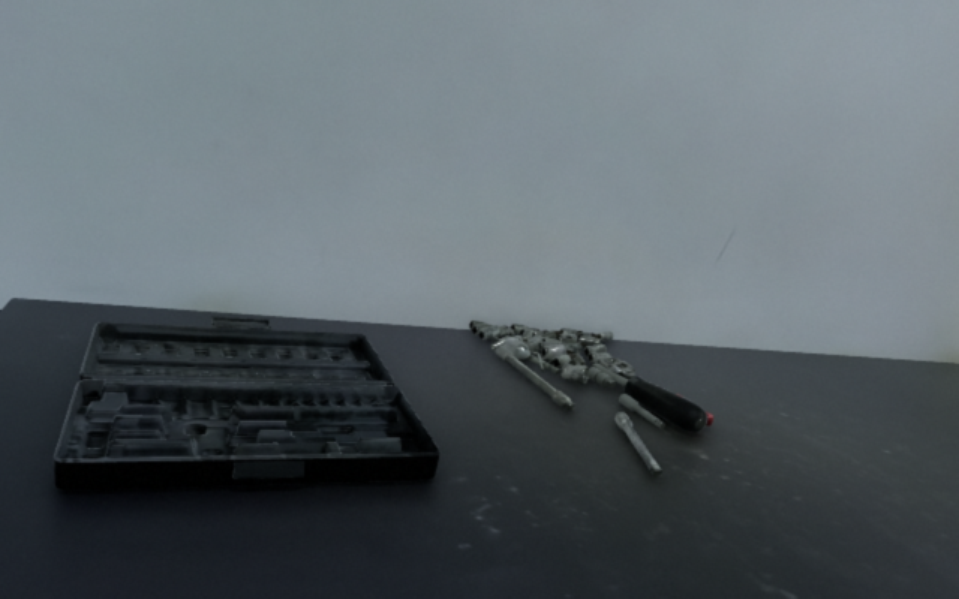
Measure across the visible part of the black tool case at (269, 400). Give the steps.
Real span ≈ 23.1 cm
Opposite edges: (68, 406), (404, 396)
Span in the image = √((404 - 68)² + (406 - 396)²) = 336 px
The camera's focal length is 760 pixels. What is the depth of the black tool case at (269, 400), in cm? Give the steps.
Distance from the camera = focal length × real span / span in the image = 760 × 23.1 / 336 = 52.2 cm
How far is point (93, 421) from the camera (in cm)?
47.5
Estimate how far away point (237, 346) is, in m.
0.659
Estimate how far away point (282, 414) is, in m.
0.524
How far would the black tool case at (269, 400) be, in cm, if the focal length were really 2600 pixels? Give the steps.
Distance from the camera = focal length × real span / span in the image = 2600 × 23.1 / 336 = 178.8 cm
